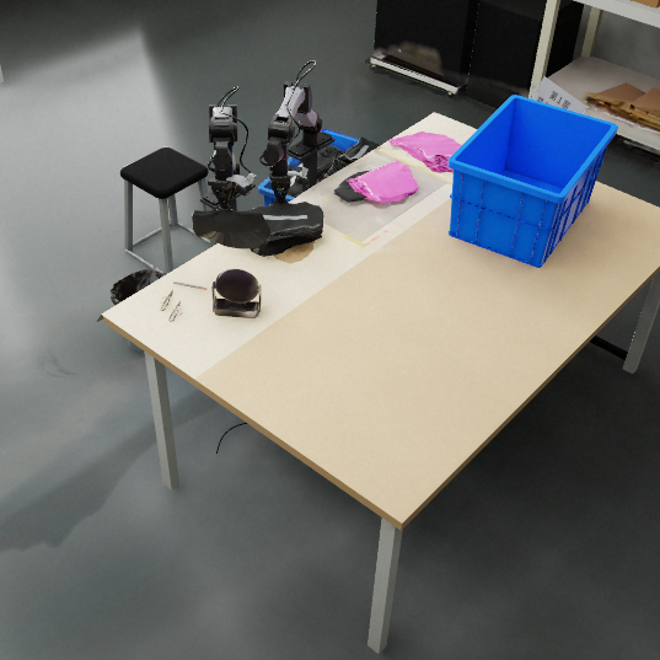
Distance (the blue crate @ (515, 168), pixel (398, 240)): 0.65 m
Distance (the padded stool @ (172, 177), pixel (411, 181)): 1.14 m
Distance (pixel (606, 441), pixel (556, 545)): 0.56 m
Distance (pixel (588, 223), pixel (94, 543)): 2.09 m
sensor-to-padded stool @ (172, 177) distance: 4.05 m
depth reading for the blue crate @ (515, 168): 3.59 m
sensor-to-pixel (411, 181) distance: 3.51 m
pixel (94, 543) depth from viewpoint: 3.16 m
